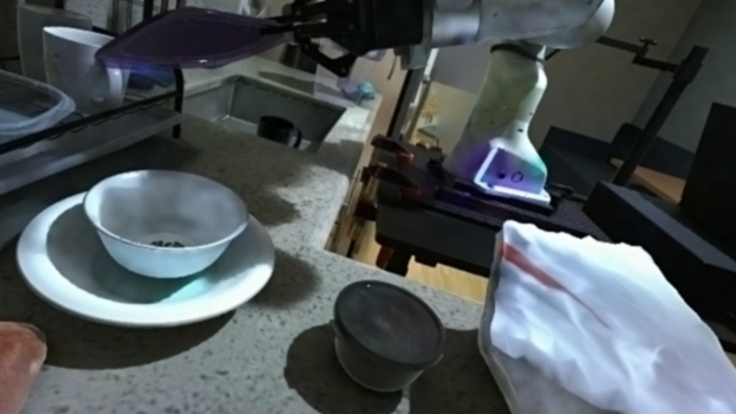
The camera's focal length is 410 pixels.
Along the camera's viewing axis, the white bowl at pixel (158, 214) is 46 cm out.
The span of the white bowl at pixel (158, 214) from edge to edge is 13 cm.
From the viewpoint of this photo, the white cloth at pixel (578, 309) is 36 cm away.
